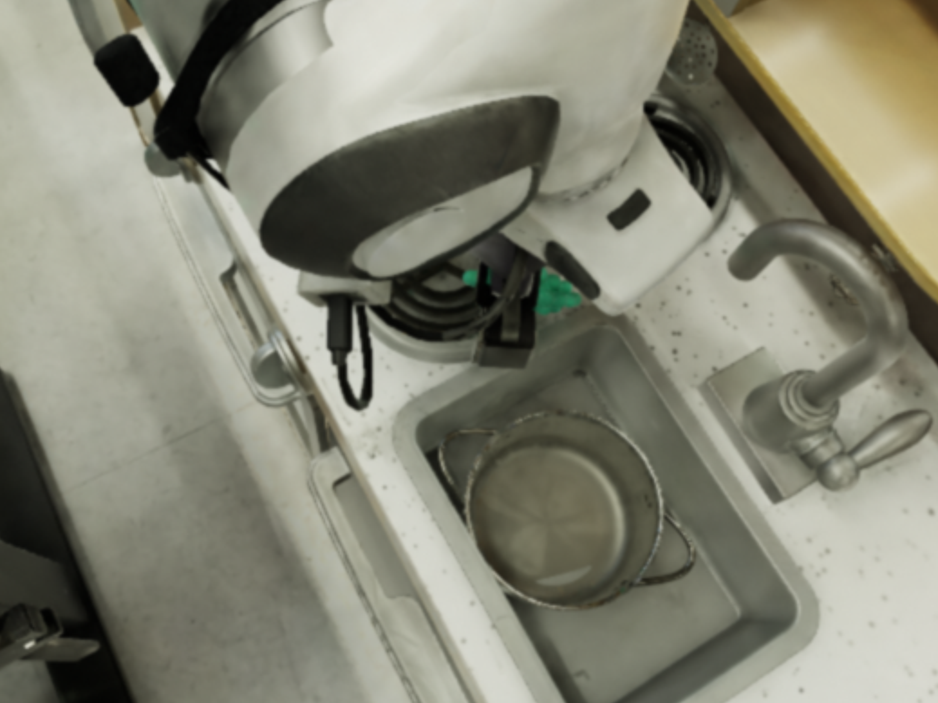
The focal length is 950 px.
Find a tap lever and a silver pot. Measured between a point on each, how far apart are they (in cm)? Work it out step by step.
Tap lever: pixel (875, 445), depth ~ 57.5 cm
Silver pot: pixel (593, 494), depth ~ 67.5 cm
Offset across the image ~ 16.2 cm
Depth offset = 67.5 - 57.5 = 10.0 cm
Distance = sqrt(offset across the image**2 + depth offset**2) = sqrt(16.2**2 + 10.0**2) = 19.0 cm
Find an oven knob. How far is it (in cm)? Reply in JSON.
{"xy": [273, 362], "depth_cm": 66.9}
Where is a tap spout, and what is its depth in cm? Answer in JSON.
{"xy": [866, 360], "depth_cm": 49.2}
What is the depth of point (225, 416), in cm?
118.6
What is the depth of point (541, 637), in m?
0.637
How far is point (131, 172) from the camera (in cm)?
130.1
